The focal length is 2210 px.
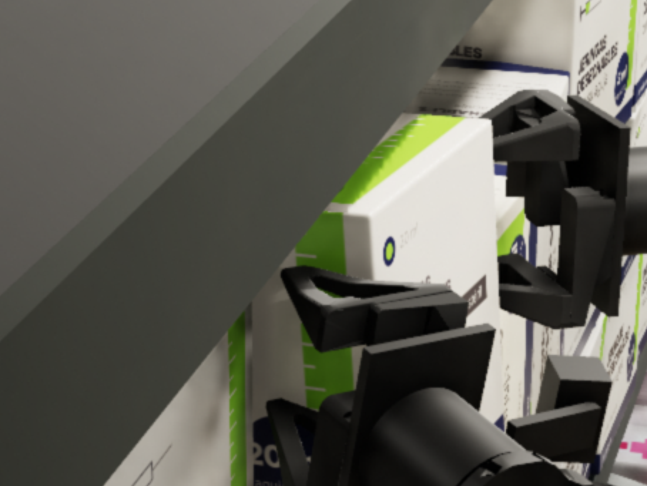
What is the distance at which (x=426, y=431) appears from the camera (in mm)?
897

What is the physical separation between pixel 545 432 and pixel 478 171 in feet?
0.569

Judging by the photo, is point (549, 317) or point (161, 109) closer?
point (161, 109)

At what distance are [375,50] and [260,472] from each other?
0.224 metres

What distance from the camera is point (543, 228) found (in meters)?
1.416

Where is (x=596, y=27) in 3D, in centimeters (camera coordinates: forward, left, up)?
(154.9, -19.2, 15.1)

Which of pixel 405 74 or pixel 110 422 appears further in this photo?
pixel 405 74

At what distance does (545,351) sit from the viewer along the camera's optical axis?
1.485m

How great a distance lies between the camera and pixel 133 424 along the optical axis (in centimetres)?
68.3

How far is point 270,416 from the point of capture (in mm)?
1006

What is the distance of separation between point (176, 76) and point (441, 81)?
704mm

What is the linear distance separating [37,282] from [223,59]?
8.48 inches

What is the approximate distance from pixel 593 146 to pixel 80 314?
0.562 m

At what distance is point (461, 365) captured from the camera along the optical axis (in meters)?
0.926

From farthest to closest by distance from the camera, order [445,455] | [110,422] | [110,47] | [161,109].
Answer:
[445,455] > [110,47] > [161,109] > [110,422]

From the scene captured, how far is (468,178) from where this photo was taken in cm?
106.9

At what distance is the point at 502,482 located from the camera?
2.854 ft

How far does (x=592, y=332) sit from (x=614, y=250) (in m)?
0.587

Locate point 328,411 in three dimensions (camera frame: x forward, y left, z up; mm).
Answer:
(924, -2, -70)

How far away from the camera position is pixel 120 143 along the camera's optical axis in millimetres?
718

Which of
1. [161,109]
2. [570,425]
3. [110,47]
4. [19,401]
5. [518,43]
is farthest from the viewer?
[518,43]

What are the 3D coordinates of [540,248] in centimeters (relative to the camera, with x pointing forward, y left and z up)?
(141.1, -13.9, -0.4)

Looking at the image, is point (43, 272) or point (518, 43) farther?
point (518, 43)
